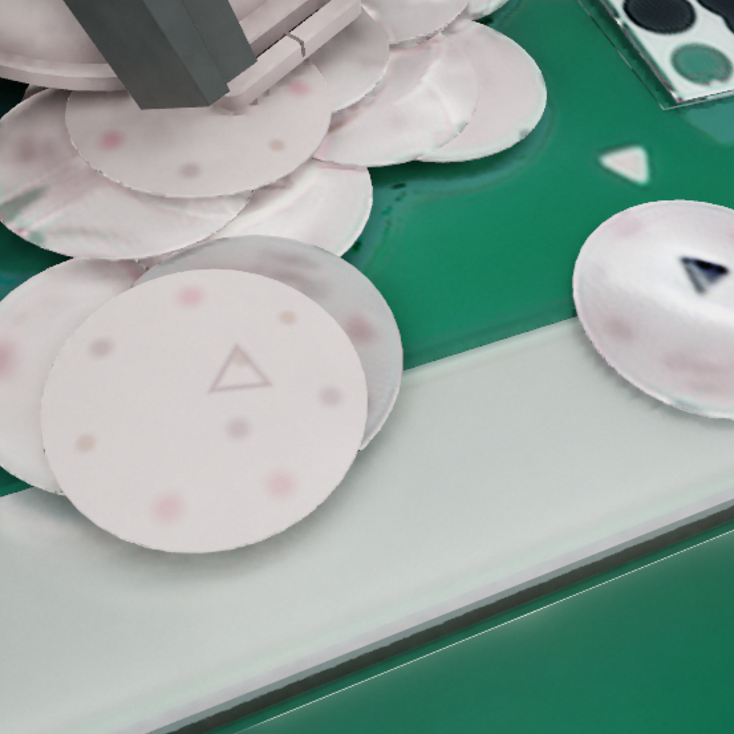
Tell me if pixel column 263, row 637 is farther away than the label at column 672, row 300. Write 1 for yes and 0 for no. 0
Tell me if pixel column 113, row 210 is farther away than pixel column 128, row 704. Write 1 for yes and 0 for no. 1
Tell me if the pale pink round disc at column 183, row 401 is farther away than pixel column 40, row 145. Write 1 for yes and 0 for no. 0
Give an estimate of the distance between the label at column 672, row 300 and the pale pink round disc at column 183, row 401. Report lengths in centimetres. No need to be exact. 9
